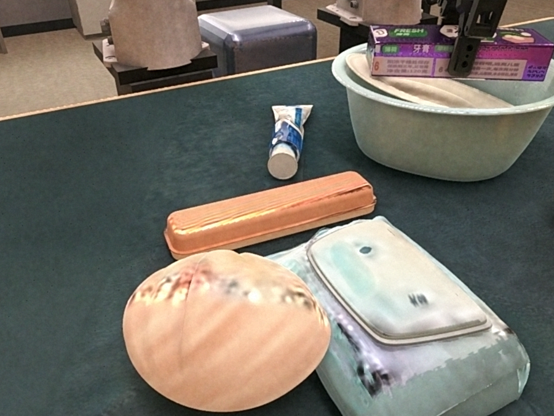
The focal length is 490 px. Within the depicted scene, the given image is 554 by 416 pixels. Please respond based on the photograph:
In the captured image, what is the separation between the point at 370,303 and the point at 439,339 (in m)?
0.043

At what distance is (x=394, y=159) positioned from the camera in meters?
0.527

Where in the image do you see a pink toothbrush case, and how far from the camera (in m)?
[313, 202], 0.449 m

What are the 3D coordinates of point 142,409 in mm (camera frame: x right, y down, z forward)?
(-84, 125, 305)

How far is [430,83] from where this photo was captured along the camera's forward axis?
0.611m

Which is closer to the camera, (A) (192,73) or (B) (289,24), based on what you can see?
(A) (192,73)

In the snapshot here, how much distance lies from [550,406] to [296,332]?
0.173m

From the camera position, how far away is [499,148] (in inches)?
19.14

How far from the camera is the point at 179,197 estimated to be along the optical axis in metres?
0.508

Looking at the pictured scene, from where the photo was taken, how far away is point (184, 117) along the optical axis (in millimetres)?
675

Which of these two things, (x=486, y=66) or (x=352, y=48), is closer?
(x=486, y=66)

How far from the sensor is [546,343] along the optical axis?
345 millimetres

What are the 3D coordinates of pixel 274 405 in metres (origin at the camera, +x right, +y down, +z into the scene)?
(-0.002, 0.123, 0.307)

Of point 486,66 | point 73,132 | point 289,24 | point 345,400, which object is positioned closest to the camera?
point 345,400

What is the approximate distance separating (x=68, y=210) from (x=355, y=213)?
28.4cm

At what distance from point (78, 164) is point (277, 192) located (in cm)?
25.7

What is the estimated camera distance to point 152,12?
765 millimetres

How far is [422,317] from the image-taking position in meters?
0.291

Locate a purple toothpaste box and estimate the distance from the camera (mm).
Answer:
(436, 47), 494 mm
